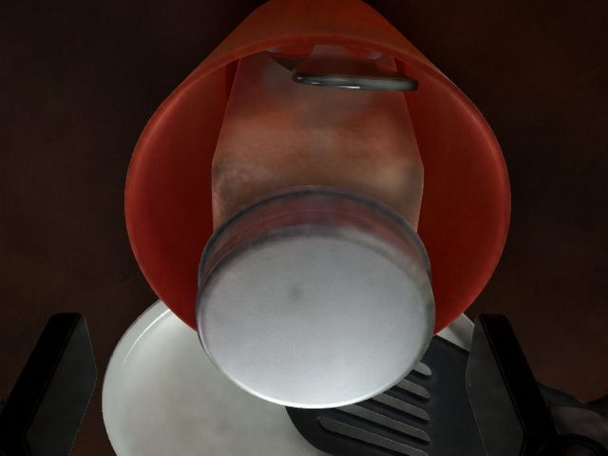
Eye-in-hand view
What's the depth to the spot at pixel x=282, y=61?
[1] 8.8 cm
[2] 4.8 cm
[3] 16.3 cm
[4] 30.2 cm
3
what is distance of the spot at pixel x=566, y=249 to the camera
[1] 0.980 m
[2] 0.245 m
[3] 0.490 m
2
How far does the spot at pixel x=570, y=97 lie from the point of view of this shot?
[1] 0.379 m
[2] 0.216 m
2
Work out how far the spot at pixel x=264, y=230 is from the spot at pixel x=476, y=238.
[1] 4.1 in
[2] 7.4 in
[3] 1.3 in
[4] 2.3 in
4
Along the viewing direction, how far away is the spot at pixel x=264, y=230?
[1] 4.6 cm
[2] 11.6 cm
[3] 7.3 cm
2
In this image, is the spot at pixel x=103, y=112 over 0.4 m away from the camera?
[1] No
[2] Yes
1
